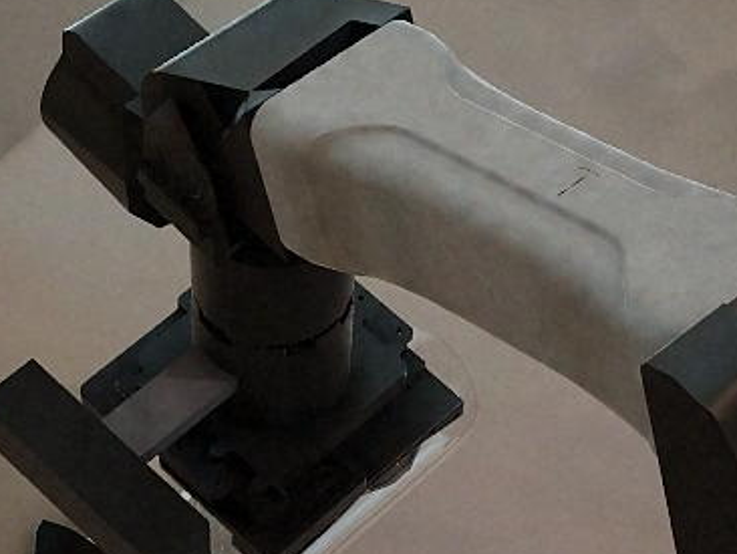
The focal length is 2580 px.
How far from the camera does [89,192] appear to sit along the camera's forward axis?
1170 millimetres

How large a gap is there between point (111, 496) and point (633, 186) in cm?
25.9

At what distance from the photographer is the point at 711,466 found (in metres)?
0.628

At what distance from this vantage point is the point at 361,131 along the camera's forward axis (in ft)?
2.432

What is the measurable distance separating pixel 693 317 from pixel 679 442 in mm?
32

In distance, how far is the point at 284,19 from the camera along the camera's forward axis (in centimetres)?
80.3

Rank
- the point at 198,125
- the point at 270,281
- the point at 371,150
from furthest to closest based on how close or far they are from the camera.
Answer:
the point at 270,281 > the point at 198,125 > the point at 371,150

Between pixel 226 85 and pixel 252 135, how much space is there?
23 millimetres

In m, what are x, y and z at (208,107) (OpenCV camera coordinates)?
(-0.048, -0.051, 0.782)

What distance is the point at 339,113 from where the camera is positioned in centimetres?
74.8

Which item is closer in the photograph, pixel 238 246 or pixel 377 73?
pixel 377 73

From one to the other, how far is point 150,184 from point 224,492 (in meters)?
0.149

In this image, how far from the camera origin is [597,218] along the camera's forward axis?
68.3cm

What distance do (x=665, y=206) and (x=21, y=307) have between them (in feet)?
1.662

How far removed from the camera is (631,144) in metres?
1.193

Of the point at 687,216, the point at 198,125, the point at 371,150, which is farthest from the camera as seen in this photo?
the point at 198,125

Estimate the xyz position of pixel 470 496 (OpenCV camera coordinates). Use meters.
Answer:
(0.042, 0.091, 1.077)

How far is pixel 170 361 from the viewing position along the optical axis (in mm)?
939

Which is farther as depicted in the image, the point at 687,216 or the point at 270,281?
the point at 270,281

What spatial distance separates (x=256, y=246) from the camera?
0.840 metres

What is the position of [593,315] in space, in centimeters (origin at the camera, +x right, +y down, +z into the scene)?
(5.9, 1.0, 67.4)

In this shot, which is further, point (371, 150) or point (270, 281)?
point (270, 281)

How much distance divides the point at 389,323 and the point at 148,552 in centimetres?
14.8
